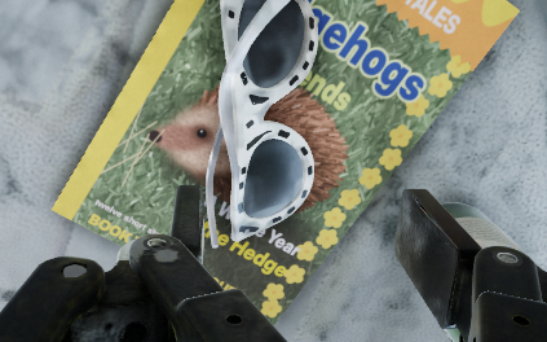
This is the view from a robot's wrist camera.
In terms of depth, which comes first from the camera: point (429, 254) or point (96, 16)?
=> point (429, 254)
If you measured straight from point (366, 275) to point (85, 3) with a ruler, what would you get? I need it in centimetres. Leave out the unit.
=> 19.6
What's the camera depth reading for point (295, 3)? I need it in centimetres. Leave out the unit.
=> 24.5
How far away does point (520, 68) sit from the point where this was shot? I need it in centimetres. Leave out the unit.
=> 28.1
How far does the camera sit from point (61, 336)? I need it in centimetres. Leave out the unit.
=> 9.8
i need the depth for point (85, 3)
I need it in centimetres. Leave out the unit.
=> 24.5
